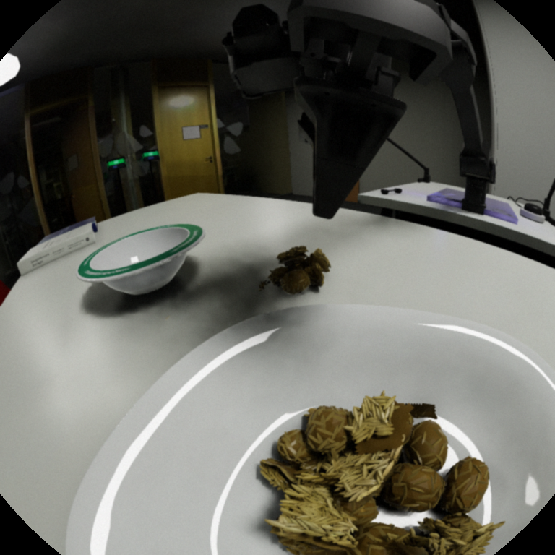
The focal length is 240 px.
### Compare point (121, 256) with point (375, 135): which one is closer to the camera?
A: point (121, 256)
B: point (375, 135)
B: point (375, 135)

### In the actual world, point (332, 48) is how far from point (59, 417)?
A: 505mm
B: 301mm
B: 301mm

### Estimate the real-world distance between the white bowl at pixel (140, 253) and point (121, 256).
A: 13mm
B: 30mm
C: 65mm
B: 30mm

